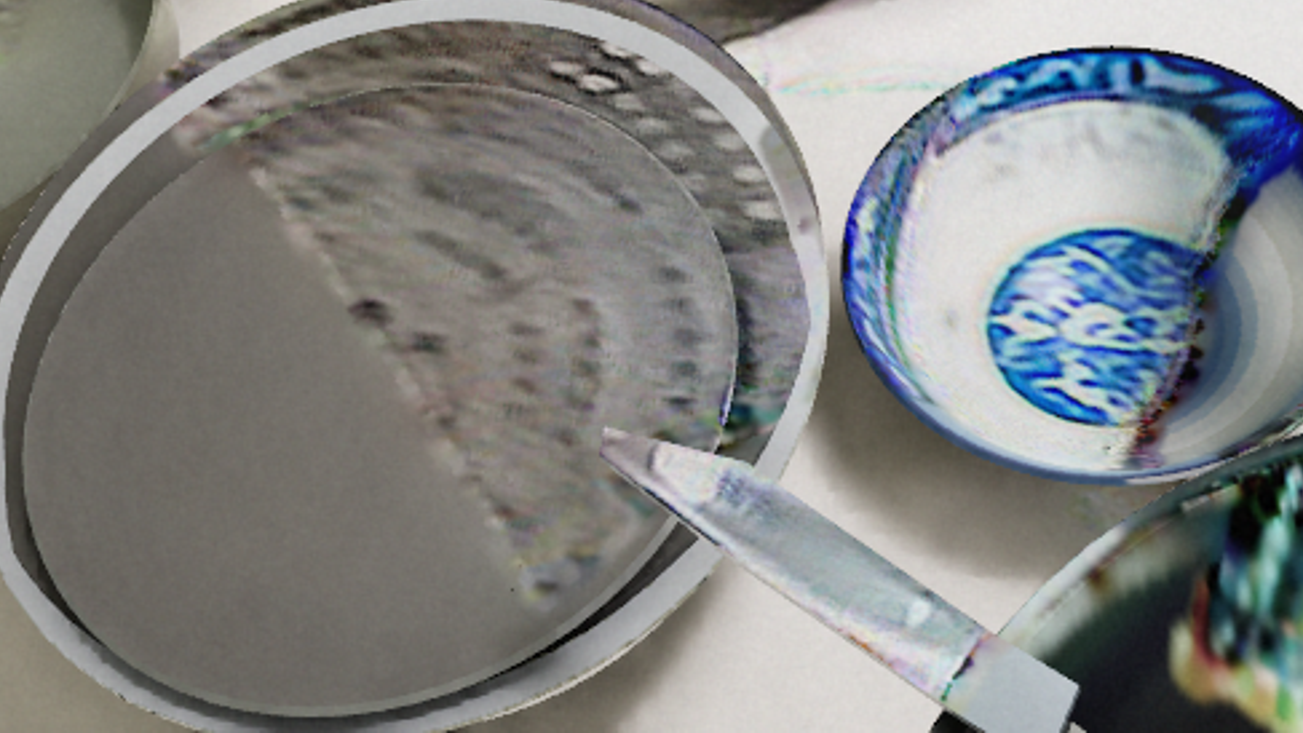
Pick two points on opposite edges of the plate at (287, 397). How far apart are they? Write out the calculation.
Physical size: about 21.3 cm
Edges: (45, 567), (713, 233)
Size in pixels = sqrt((713 - 45)^2 + (567 - 233)^2) = 747 px
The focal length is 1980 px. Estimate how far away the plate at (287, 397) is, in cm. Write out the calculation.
Distance = focal length * physical size / size in pixels = 1980 * 21.3 / 747 = 56.5 cm
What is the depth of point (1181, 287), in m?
0.630
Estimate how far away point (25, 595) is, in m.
0.564
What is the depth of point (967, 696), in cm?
41.7
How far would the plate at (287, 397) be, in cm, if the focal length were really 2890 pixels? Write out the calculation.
Distance = focal length * physical size / size in pixels = 2890 * 21.3 / 747 = 82.4 cm
